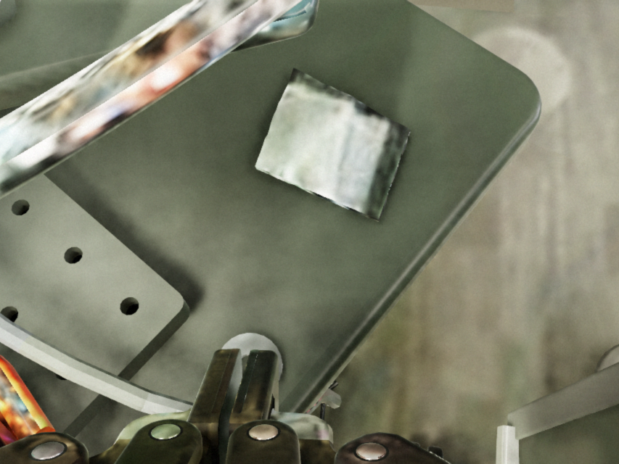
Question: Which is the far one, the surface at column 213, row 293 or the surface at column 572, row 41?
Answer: the surface at column 572, row 41

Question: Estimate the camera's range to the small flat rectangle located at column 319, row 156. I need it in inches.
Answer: 8.8 inches

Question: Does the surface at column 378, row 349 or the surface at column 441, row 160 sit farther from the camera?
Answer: the surface at column 378, row 349

